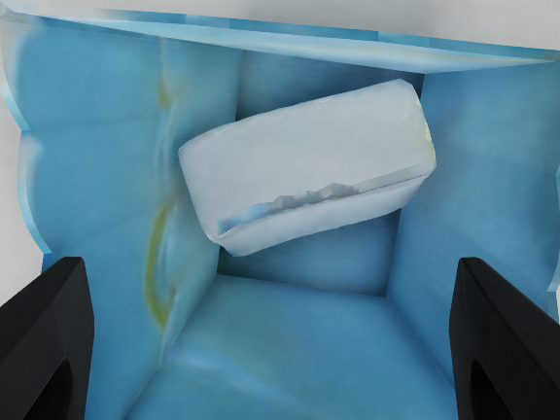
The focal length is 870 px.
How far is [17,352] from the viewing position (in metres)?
0.094

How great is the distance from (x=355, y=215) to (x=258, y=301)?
0.036 metres

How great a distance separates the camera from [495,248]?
153 millimetres

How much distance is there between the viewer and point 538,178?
0.448 ft

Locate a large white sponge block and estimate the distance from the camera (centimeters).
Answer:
(234, 174), 16.0 centimeters

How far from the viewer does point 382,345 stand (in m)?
0.187

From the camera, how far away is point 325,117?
0.162 m

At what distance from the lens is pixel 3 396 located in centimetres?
9.0

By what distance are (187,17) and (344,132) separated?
0.145 feet

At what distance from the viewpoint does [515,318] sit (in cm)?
10.0

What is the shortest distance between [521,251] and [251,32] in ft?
0.186

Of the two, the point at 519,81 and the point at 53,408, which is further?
the point at 519,81

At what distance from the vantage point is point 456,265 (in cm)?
16.9

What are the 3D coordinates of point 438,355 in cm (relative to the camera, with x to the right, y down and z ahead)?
(3.3, 3.0, 17.8)

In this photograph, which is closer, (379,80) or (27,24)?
(27,24)

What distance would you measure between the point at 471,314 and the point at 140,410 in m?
0.073

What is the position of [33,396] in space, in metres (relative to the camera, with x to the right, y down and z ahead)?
(-0.028, 0.021, 0.100)

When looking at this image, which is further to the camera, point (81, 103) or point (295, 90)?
point (295, 90)
